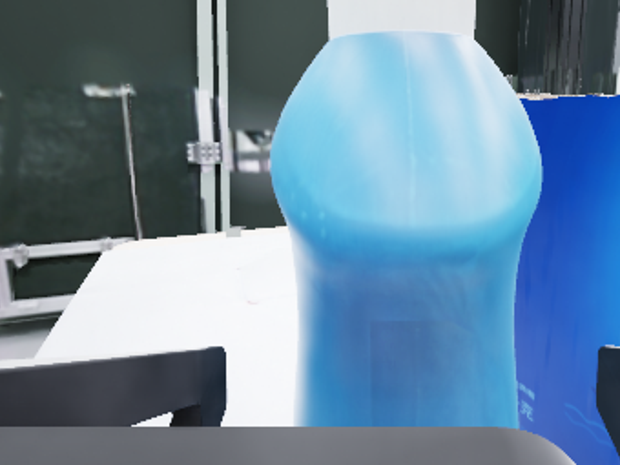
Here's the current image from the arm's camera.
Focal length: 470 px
1. What's the z-distance of the point at <130, 148> from the camera? A rough figure will do.
179 cm.
2. In three-dimensional space, how far apart are the blue plastic bottle at <387, 225> and the point at <617, 296>? A rough figure will do.
13 cm.
3. Is the point at <93, 117> more remote from the camera than the point at <436, 225>?
Yes.
4. how far away is the point at <360, 409> from the camera in this shot
A rough figure will do.
8 cm.
5. Looking at this photo, is the blue plastic bottle at <387, 225> farther from the camera than the point at <108, 41>?
No.
6. Please identify which of the point at <485, 327> and the point at <617, 296> is nearest the camera.
The point at <485, 327>.
